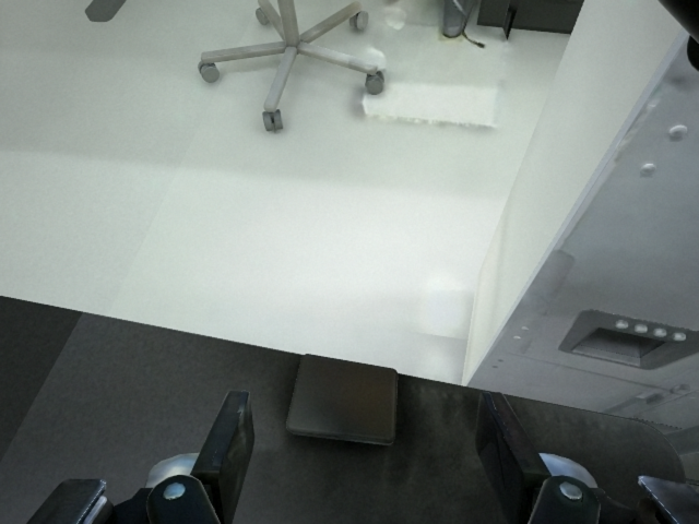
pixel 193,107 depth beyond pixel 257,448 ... 1.256 m
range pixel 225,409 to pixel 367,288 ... 0.960 m
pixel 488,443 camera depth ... 0.133 m
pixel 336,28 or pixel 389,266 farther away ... Pixel 336,28
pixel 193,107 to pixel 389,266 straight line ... 0.878 m
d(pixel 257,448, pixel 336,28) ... 1.710 m
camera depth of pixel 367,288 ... 1.087 m
